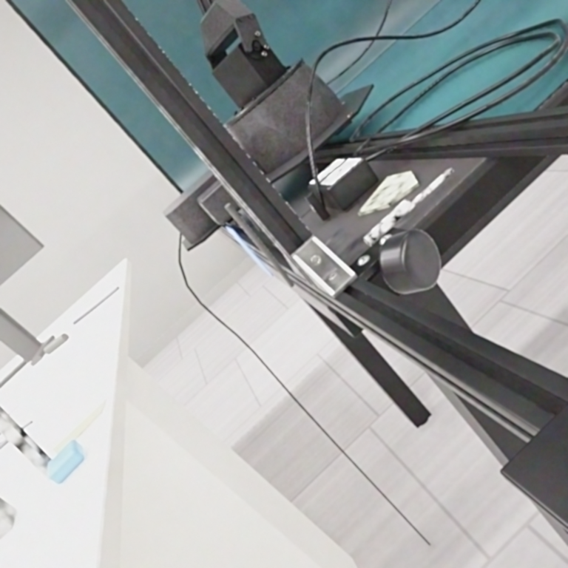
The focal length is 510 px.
- Estimate the distance from the camera to the coiled black cable near (455, 59). Use cm. Roughly is fine.
- Roughly 55 centimetres from the viewpoint.
- Which is farther from the spot the photo was taken from, the box near (350, 178) or the spot at pixel (504, 382)?
- The box near (350, 178) is farther.
- Distance from camera to the spot at pixel (52, 336) minus distance to the spot at pixel (518, 180): what is it in cm? Roughly is fine.
- About 85 centimetres further away.
- How much distance separates the camera from the small blue block near (58, 471) in cm? Roughly is fine.
- 47 centimetres, roughly.
- Is the spot at pixel (384, 314) nearer the camera than the spot at pixel (390, 111), or is it the reverse?
- It looks like the spot at pixel (384, 314) is nearer.
- Estimate the distance from the camera to the spot at pixel (258, 29). Use cm. Roughly is fine.
- The depth is 56 centimetres.
- What distance is there between the small blue block near (58, 471) and the coiled black cable near (455, 59) in cm? Roughly is fine.
- Roughly 58 centimetres.
